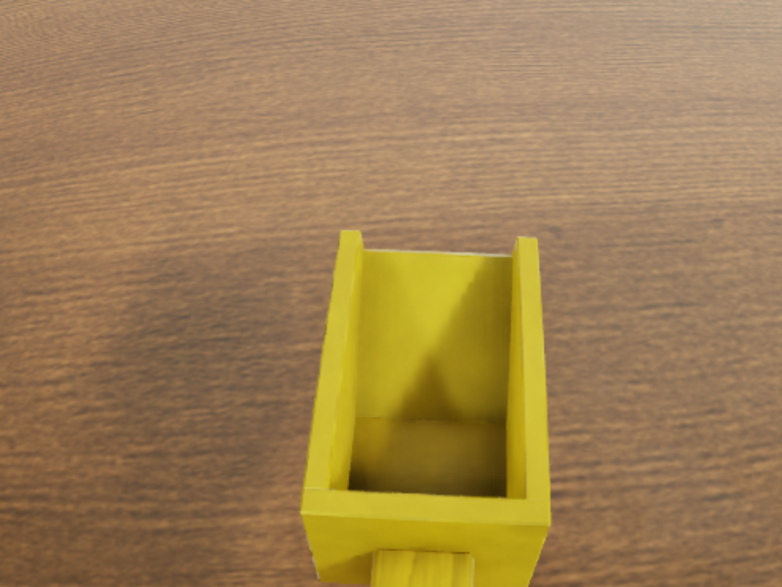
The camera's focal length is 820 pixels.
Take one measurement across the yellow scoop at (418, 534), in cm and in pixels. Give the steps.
True span ~ 2.8 cm
Opposite edges: (304, 530), (545, 539)
Span in the image = sqrt((545 - 304)**2 + (539 - 530)**2) = 241 px
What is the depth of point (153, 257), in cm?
20.0
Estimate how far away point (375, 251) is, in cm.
11.9
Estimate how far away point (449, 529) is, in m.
0.091
